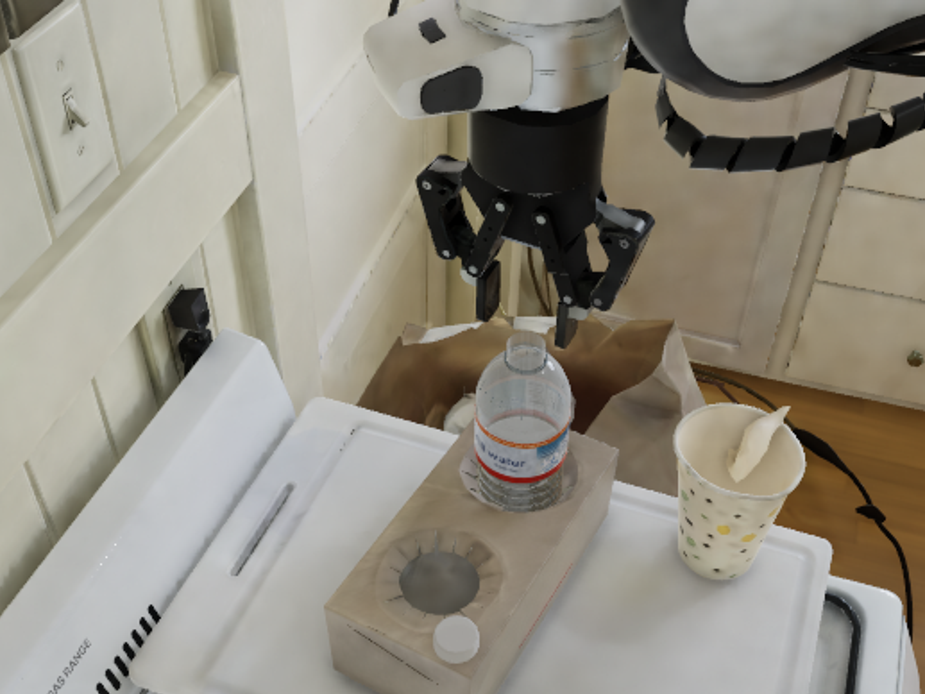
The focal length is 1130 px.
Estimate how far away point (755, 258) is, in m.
2.17
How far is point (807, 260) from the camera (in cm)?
214.4
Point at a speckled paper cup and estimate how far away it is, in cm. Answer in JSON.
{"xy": [734, 523], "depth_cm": 77.2}
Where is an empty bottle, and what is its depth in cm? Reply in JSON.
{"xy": [503, 423], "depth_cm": 73.0}
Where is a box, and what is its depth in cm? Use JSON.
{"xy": [509, 578], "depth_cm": 73.2}
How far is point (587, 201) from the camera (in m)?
0.62
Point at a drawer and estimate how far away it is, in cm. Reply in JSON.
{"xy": [845, 317], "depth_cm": 219.9}
